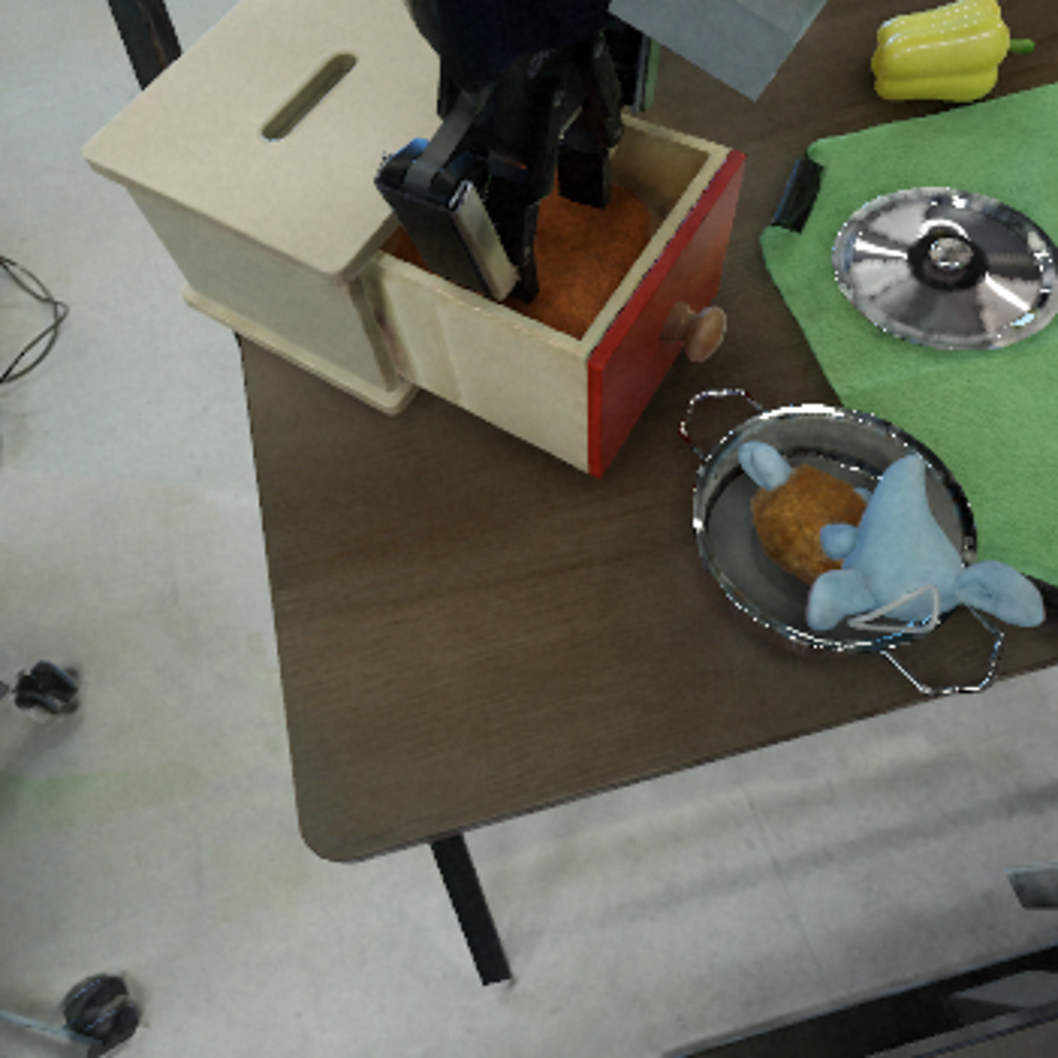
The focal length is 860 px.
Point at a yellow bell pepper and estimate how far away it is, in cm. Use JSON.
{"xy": [920, 61], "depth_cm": 43.9}
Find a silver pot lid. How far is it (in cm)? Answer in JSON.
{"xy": [935, 239], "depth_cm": 40.6}
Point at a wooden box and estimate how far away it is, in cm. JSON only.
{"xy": [287, 227], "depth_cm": 33.2}
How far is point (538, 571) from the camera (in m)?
0.360
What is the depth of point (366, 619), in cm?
36.0
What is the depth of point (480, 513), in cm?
37.8
